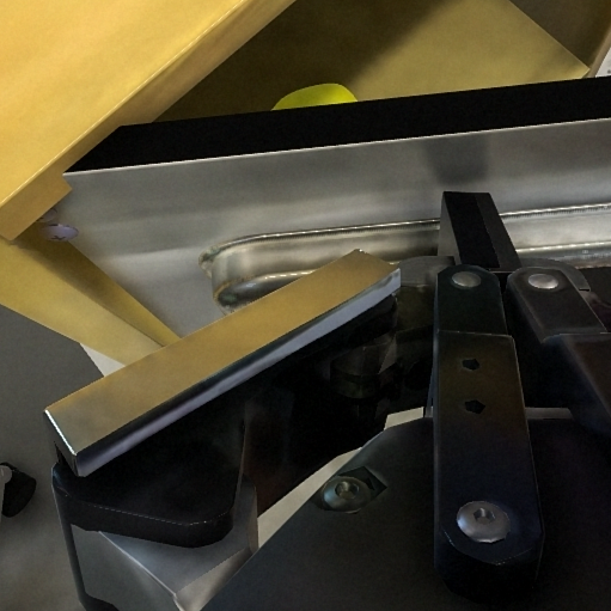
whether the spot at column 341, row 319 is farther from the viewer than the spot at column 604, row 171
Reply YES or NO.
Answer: NO
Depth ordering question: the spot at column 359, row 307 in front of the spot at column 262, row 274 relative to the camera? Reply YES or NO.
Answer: YES
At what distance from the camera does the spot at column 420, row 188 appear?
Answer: 16.5 centimeters, roughly.
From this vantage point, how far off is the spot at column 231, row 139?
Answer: Somewhere near 14.6 centimeters.
